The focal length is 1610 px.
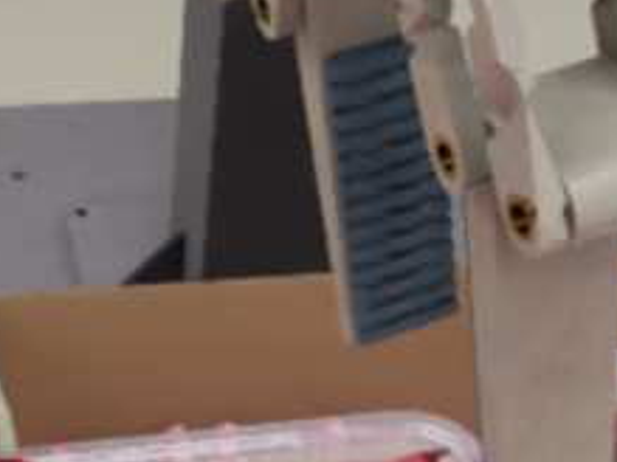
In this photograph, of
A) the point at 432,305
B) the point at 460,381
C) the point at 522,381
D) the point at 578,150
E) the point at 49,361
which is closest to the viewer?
the point at 578,150

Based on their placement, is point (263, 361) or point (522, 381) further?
point (263, 361)

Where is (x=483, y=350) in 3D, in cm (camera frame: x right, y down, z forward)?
(2.5, 1.7, 22.6)

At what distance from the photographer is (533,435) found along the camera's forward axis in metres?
0.234

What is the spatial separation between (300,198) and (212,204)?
58 mm

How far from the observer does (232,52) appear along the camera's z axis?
3.203 ft

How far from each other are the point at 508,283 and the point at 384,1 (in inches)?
2.30

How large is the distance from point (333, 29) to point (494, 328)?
0.192 feet

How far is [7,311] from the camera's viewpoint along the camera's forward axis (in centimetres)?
73.5

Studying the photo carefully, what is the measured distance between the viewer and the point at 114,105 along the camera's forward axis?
1390 mm

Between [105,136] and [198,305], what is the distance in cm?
62.1

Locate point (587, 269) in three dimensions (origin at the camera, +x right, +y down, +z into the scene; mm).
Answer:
(38, 5, 221)

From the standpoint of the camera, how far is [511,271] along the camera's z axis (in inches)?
8.46

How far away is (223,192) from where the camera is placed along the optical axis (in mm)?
1049

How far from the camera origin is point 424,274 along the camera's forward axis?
27.6 cm

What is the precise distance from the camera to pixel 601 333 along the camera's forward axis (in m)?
0.229

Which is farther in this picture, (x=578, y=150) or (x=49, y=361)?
(x=49, y=361)

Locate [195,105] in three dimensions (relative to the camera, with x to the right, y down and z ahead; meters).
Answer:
(-0.074, -0.082, 1.072)

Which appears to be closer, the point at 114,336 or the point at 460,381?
the point at 114,336

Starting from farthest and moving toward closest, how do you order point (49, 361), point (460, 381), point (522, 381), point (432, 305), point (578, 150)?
point (460, 381) > point (49, 361) > point (432, 305) > point (522, 381) > point (578, 150)

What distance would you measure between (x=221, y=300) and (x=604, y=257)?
21.50 inches

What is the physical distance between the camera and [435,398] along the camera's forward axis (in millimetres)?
806

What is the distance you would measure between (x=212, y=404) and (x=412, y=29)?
1.922 feet
